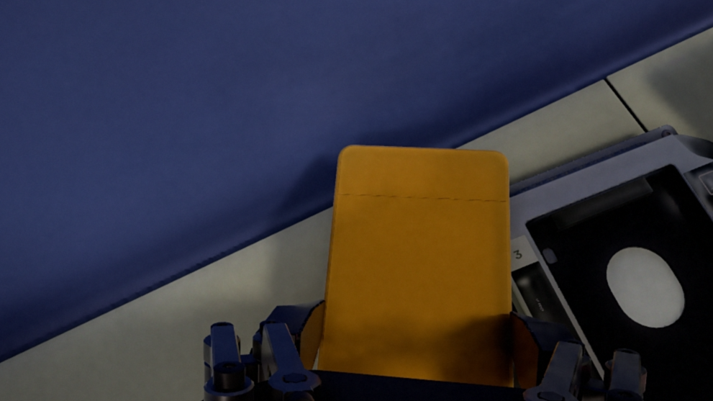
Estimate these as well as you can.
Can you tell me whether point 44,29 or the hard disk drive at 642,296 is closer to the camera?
Point 44,29

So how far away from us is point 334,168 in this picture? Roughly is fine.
~29 centimeters

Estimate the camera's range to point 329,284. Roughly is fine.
~23 centimeters

